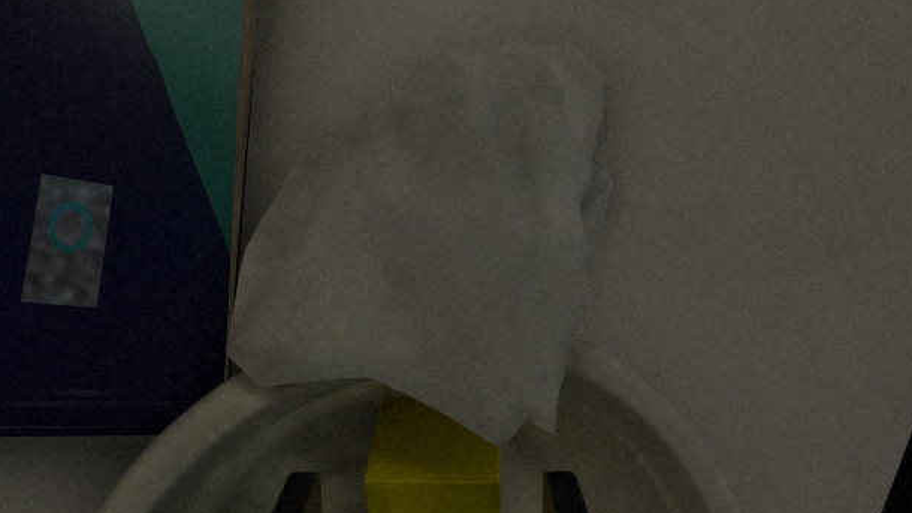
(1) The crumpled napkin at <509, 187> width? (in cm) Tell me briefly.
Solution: Maybe 6.5 centimeters.
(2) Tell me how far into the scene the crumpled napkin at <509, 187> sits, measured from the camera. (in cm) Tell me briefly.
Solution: Looks like 13.8 centimeters.
